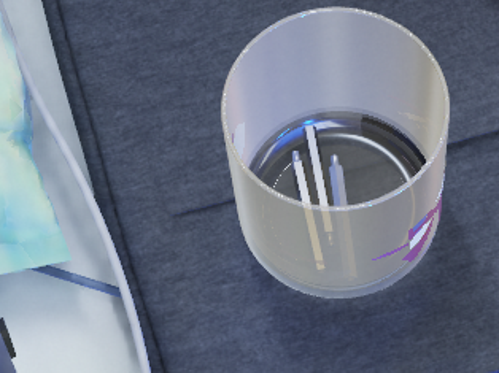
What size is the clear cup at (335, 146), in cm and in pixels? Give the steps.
Actual span ~ 11.0 cm
Opposite edges: (335, 6), (335, 298)
Apparent span = 298 - 6 = 292 px
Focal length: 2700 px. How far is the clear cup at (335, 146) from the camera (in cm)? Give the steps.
Distance = focal length * actual span / apparent span = 2700 * 11.0 / 292 = 101.7 cm
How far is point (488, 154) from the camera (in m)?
1.02
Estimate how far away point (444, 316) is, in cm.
98.8
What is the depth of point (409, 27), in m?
1.04
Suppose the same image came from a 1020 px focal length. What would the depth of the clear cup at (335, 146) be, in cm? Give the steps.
Distance = focal length * actual span / apparent span = 1020 * 11.0 / 292 = 38.4 cm
